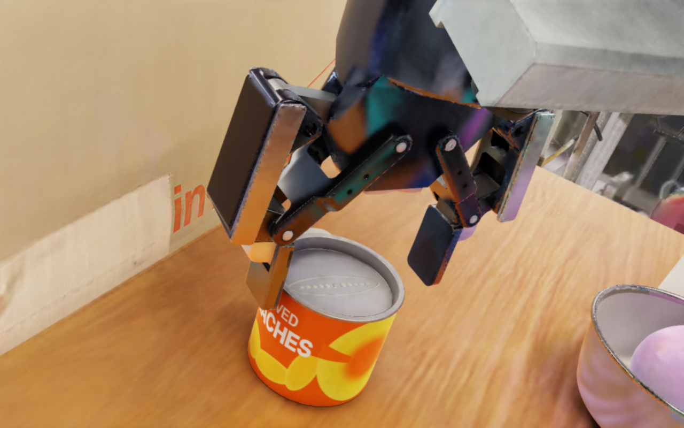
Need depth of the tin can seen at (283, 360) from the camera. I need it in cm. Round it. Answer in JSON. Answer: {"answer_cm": 32}
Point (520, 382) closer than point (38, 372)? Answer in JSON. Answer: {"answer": false}
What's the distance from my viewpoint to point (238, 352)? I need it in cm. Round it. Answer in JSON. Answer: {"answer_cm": 35}
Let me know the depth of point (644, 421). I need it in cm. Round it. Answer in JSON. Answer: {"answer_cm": 34}
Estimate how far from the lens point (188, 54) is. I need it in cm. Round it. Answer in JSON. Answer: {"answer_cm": 41}
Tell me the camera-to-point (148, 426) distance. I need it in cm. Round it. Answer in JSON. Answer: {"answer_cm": 30}
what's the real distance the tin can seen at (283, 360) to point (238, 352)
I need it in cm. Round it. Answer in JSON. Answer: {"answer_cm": 4}
